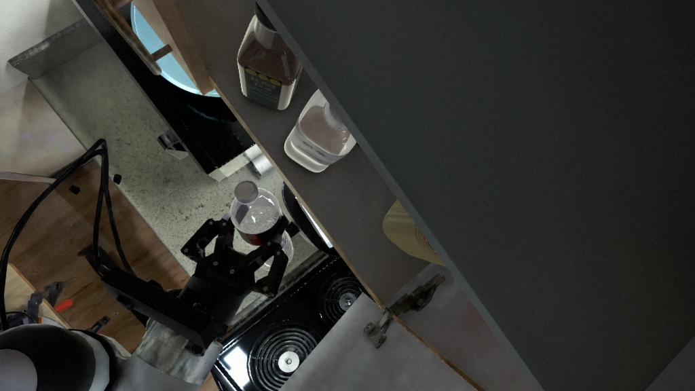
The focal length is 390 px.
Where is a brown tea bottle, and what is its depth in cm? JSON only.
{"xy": [269, 53], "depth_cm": 36.8}
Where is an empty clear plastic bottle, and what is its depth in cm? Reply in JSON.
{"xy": [260, 214], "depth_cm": 48.9}
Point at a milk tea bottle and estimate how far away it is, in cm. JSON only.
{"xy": [317, 147], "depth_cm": 37.7}
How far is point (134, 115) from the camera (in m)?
1.078
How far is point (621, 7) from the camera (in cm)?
22.2
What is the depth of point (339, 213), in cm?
53.5
